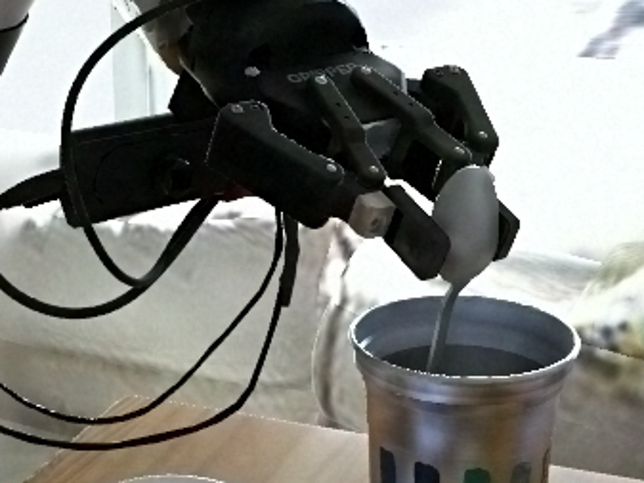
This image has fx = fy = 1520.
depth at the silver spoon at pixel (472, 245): 24.2 inches
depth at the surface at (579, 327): 72.6 inches
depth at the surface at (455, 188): 24.0 inches
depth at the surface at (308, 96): 25.8 inches
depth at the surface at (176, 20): 27.6 inches
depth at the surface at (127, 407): 34.2 inches
